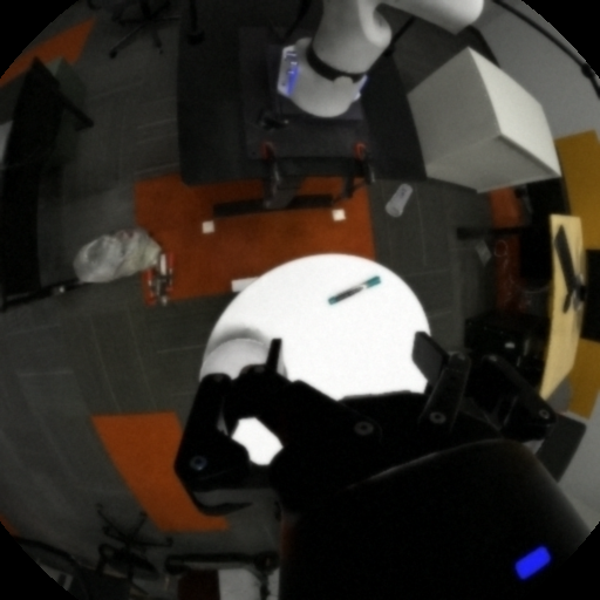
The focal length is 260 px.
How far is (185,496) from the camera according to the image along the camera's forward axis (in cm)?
127.0

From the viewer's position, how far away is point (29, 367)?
928 millimetres

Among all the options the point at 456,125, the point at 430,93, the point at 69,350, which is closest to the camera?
the point at 456,125

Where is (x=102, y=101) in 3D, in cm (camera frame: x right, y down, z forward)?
(-116.4, -117.0, 86.1)

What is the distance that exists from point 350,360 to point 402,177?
1.541 feet

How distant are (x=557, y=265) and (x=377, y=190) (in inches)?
43.23

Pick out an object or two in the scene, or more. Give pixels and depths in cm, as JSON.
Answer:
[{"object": "cup", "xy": [404, 191], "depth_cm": 128.5}, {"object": "clamps", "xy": [161, 284], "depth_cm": 103.9}, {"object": "teal marker", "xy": [347, 292], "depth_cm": 54.5}, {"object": "plastic bag", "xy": [142, 254], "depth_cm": 92.5}, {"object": "computer tower", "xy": [488, 334], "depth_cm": 139.9}]

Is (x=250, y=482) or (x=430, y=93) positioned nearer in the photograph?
(x=250, y=482)

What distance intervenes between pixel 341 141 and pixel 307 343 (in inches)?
18.24

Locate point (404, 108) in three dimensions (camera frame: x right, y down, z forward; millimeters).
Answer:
(294, -538, 539)

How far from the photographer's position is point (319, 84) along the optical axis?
347 mm

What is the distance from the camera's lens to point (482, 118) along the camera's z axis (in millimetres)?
693

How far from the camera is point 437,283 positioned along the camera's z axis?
59.12 inches

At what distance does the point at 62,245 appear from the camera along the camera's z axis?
0.94 m

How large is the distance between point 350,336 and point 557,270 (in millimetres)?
1254

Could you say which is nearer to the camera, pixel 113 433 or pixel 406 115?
pixel 406 115

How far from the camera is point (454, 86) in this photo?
2.478ft

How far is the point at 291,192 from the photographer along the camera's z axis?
874mm
